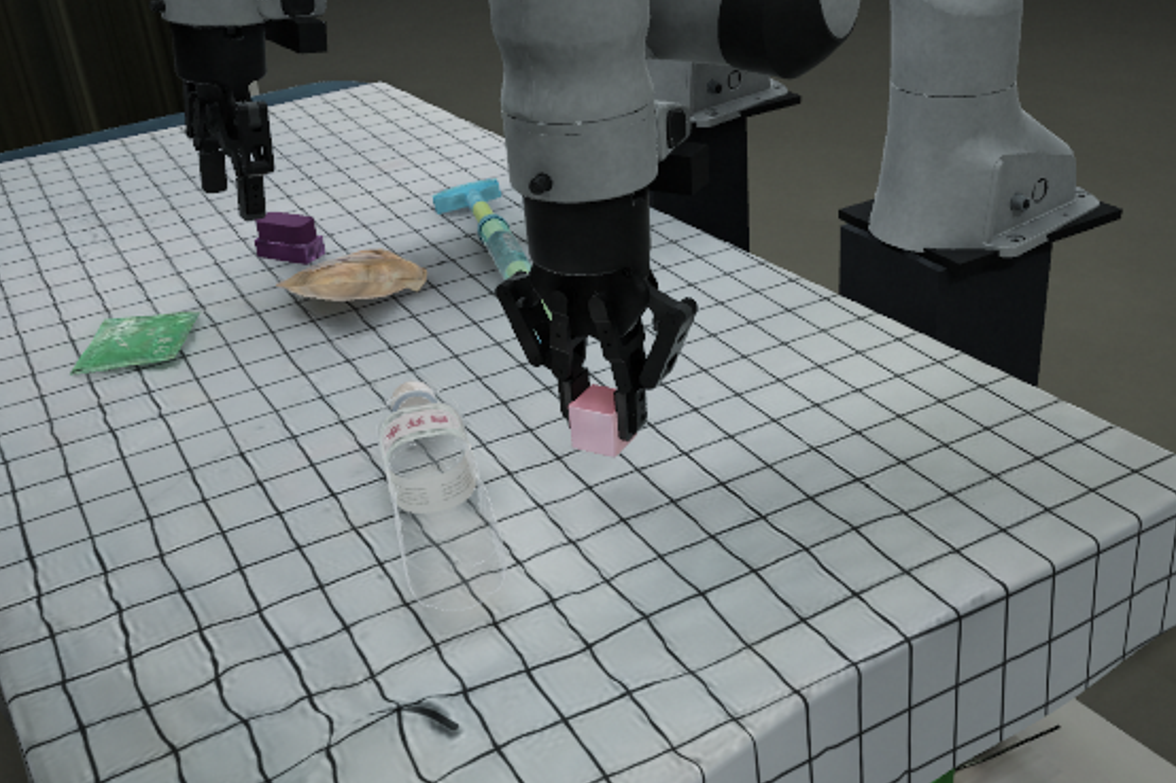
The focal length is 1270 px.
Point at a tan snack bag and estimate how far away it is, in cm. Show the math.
Location: (393, 274)
Edge pixels: (276, 285), (420, 267)
Span in pixels = √((420 - 276)² + (285 - 267)²) = 145 px
Actual span ≈ 12.9 cm
Distance = focal length · actual span / span in pixels = 1270 · 12.9 / 145 = 113.0 cm
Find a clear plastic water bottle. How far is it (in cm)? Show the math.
Location: (442, 484)
Edge pixels: (395, 508), (485, 490)
Span in pixels = √((485 - 395)² + (508 - 490)²) = 92 px
Actual span ≈ 5.5 cm
Distance = focal length · actual span / span in pixels = 1270 · 5.5 / 92 = 75.9 cm
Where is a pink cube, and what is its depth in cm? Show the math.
Location: (586, 423)
Edge pixels: (582, 392), (611, 455)
Span in pixels = √((611 - 582)² + (455 - 392)²) = 69 px
Actual span ≈ 4.6 cm
Distance = focal length · actual span / span in pixels = 1270 · 4.6 / 69 = 84.7 cm
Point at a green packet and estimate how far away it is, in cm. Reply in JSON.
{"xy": [153, 338], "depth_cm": 109.9}
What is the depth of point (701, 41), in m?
0.725
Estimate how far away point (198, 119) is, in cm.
111.4
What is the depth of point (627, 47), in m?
0.689
